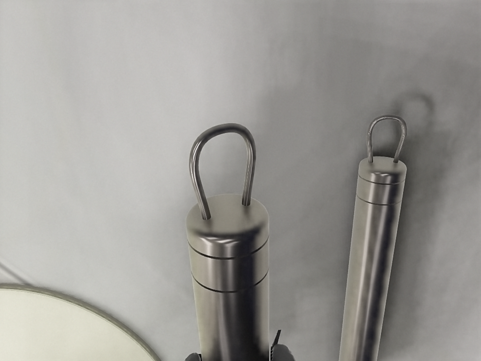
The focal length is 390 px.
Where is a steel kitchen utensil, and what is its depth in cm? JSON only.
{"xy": [236, 278], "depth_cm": 6.7}
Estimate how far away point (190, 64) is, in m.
0.13
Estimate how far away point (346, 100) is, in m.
0.13
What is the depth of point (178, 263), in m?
0.17
